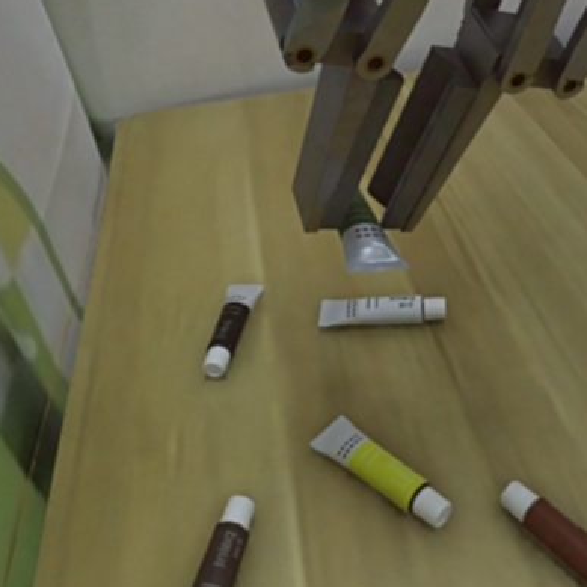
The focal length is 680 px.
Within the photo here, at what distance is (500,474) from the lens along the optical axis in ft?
0.898

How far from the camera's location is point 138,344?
364 mm

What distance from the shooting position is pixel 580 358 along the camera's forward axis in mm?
311

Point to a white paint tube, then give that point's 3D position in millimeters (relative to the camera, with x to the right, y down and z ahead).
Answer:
[399, 305], at (53, 6, 339)

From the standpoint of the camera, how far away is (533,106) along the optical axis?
1.660 ft

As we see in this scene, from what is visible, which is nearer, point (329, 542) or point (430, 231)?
point (329, 542)

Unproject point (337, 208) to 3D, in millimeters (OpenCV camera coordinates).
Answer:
(14, -27, 213)

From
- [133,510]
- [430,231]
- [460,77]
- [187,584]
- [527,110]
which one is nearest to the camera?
[460,77]

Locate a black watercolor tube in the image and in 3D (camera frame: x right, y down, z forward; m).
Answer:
[239, 308], at (-0.027, 0.007, 0.357)

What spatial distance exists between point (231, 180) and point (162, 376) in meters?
0.180

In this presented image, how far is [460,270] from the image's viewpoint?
371 millimetres

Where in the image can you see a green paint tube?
(368,243)

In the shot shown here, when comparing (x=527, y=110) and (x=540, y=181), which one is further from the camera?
(x=527, y=110)

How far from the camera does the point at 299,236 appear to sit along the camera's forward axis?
41.6 cm

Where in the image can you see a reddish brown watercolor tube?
(550,521)

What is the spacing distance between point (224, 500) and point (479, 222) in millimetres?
220

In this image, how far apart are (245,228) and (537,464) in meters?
0.230

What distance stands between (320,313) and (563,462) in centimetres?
13.8

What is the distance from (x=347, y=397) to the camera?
1.037 ft

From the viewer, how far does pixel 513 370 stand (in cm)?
31.2

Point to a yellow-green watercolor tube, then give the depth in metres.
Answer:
(388, 479), 0.267 metres

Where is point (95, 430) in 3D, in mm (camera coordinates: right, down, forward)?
(-87, 60, 325)
